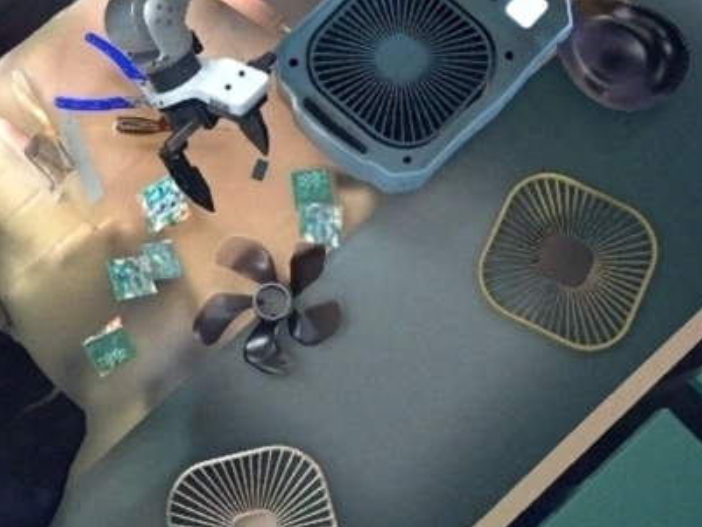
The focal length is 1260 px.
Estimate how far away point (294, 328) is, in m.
1.219
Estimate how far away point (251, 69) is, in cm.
110.0
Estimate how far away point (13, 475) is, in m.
1.172
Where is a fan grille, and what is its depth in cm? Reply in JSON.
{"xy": [566, 252], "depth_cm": 122.8}
